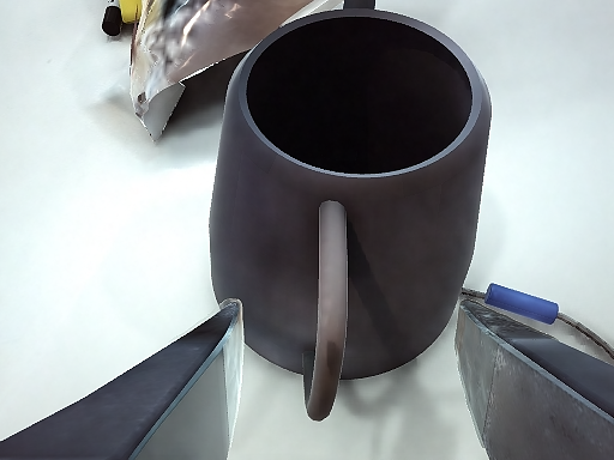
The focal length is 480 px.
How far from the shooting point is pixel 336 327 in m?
0.163

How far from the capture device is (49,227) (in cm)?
35.3

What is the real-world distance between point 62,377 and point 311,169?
22.5 centimetres

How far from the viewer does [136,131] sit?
40.0 cm

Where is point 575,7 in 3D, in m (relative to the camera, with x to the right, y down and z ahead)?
(0.266, -0.221, 0.477)

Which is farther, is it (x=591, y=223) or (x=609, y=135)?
(x=609, y=135)

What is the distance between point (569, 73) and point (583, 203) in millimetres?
142

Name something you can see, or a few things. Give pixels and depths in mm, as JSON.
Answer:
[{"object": "dark container", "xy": [313, 249], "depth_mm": 200}]

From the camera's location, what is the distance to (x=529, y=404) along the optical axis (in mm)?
75

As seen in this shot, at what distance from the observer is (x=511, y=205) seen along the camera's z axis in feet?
1.174

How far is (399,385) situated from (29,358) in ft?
0.759

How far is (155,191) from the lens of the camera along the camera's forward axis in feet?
1.208

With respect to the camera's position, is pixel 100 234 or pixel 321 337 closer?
pixel 321 337

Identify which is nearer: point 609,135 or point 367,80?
point 367,80

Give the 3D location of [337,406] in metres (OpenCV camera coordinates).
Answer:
(0.018, 0.105, 0.286)

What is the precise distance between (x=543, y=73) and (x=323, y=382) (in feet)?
1.252

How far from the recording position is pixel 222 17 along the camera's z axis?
33.8 cm

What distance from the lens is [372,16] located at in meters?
0.216
